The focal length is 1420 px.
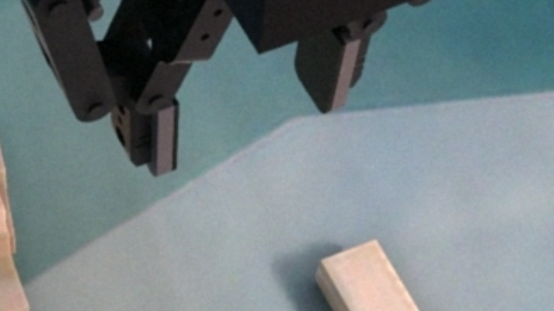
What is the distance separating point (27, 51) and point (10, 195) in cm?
7.2

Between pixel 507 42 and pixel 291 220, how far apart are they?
13.9 centimetres

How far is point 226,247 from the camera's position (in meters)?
0.56

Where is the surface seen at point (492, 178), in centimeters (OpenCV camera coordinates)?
(8.9, 1.0, 59.2)

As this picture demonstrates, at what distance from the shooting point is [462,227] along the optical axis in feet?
1.89

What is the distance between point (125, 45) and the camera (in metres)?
0.40

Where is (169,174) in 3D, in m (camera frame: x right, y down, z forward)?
(-0.044, 0.008, 0.574)

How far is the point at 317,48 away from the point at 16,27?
0.693 feet

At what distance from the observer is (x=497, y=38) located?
25.00 inches

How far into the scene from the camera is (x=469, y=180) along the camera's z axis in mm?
590

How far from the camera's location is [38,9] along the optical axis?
1.113ft

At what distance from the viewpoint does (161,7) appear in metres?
0.38

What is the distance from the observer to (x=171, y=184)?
0.57 metres

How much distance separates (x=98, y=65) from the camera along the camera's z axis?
36.9 cm

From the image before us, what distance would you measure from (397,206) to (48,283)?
0.14 m

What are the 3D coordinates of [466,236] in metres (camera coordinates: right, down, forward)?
(0.076, 0.032, 0.575)
